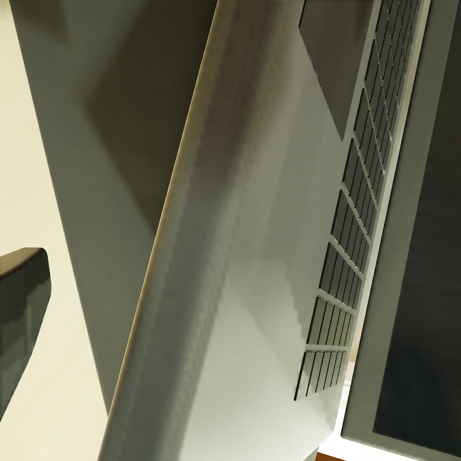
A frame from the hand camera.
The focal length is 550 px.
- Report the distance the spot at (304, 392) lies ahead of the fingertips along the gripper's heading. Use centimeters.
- 5.5 cm
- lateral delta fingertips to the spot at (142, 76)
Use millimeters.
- 34 mm left
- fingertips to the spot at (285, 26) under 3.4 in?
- yes
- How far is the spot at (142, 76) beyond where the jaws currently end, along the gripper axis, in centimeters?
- 7.2 cm
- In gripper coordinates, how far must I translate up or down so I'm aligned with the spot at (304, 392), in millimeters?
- 75 mm down
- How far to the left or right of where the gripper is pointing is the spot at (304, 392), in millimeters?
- 18 mm right
